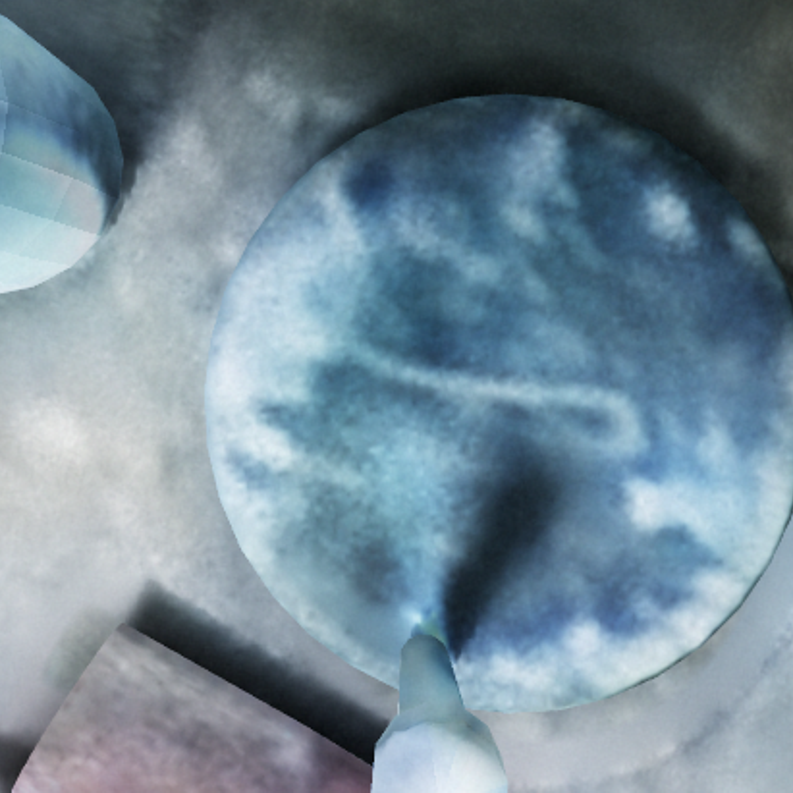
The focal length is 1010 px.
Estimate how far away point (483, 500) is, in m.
0.162
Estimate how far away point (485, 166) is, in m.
0.165
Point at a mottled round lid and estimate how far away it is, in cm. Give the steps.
Location: (537, 280)
Opposite edges: (363, 131), (654, 677)
Span in the image = √((654 - 363)² + (677 - 131)²) = 619 px
Real span ≈ 9.9 cm
Distance = focal length × real span / span in the image = 1010 × 9.9 / 619 = 16.2 cm
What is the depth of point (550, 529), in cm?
16.2
